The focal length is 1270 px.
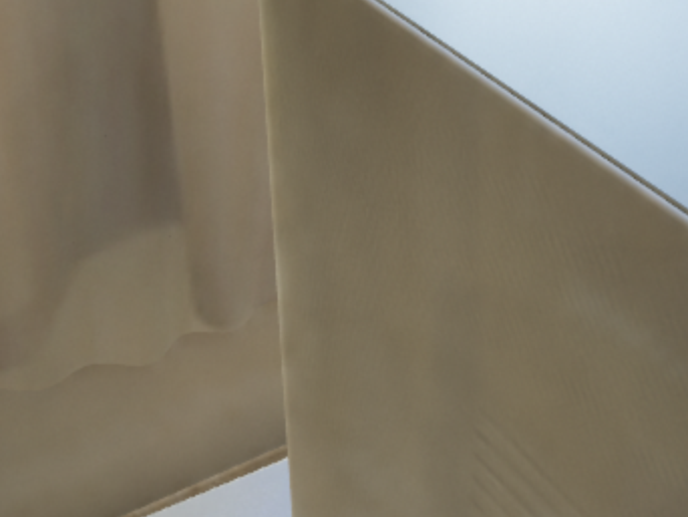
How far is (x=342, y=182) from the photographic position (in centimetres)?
25.4

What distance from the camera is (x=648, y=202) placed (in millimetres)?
172

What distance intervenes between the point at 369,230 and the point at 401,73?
0.137ft

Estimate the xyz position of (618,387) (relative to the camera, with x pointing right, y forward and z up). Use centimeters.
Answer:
(4.2, 19.3, -1.9)

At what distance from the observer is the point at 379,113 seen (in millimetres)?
231

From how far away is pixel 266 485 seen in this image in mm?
489

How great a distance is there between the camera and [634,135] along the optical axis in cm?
18.3

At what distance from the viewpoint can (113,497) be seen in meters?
1.205

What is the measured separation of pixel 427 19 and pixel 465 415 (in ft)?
0.248

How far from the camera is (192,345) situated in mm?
1161

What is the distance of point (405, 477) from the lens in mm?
276

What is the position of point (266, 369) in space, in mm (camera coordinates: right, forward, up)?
(-74, 1226, -106)

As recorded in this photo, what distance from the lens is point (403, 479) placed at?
0.911 feet

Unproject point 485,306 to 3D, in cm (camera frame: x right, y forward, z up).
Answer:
(2.5, 22.1, -0.8)
